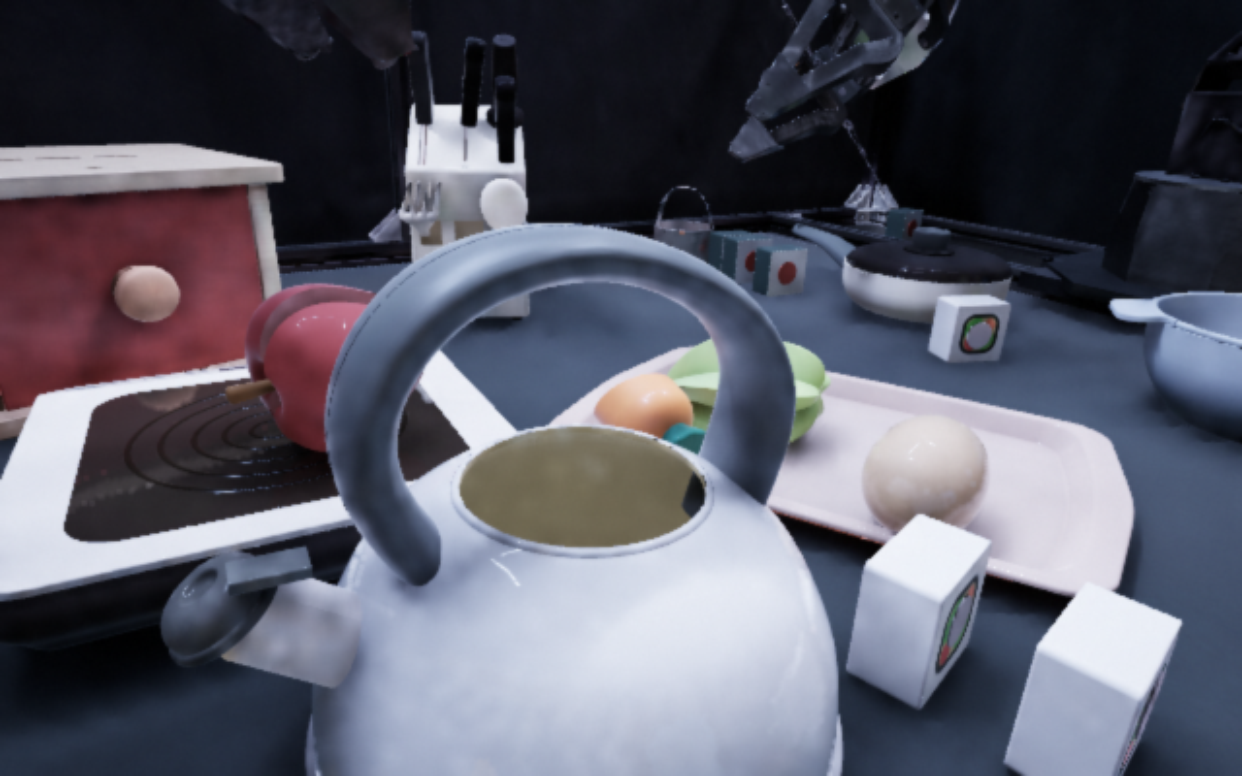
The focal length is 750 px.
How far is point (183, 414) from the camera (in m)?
0.273
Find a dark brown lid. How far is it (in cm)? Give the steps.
Position in the image: (986, 266)
Edge pixels: (852, 250), (1002, 259)
Apparent size = √((1002 − 852)² + (259 − 250)²) = 150 px
True size ≈ 10.4 cm
Distance from the camera = focal length × true size / apparent size = 750 × 10.4 / 150 = 52.0 cm
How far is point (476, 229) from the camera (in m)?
0.480
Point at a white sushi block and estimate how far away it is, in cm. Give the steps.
Position in the image: (946, 571)
Edge pixels: (893, 696), (937, 520)
Apparent size = √((937 − 893)² + (696 − 520)²) = 181 px
True size ≈ 5.0 cm
Distance from the camera = focal length × true size / apparent size = 750 × 5.0 / 181 = 20.7 cm
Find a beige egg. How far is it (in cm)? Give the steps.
Position in the image: (932, 454)
Edge pixels: (861, 473), (989, 473)
Apparent size = 989 − 861 = 128 px
True size ≈ 4.1 cm
Distance from the camera = focal length × true size / apparent size = 750 × 4.1 / 128 = 24.0 cm
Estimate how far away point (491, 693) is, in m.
0.125
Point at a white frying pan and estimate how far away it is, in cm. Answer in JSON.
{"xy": [915, 305], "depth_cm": 51.4}
